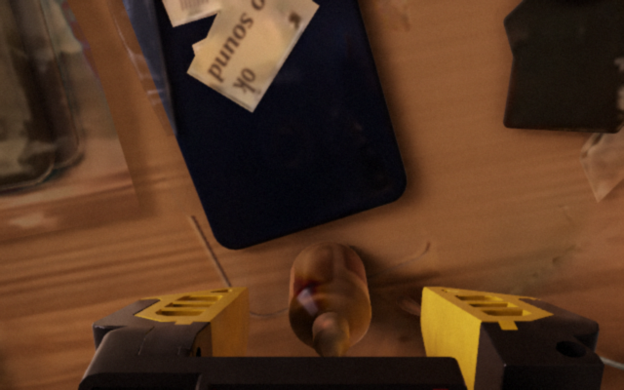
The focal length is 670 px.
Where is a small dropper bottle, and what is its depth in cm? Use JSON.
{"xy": [345, 294], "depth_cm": 20.6}
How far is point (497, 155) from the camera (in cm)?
22.6
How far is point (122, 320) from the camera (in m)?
0.148
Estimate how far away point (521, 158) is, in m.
0.226
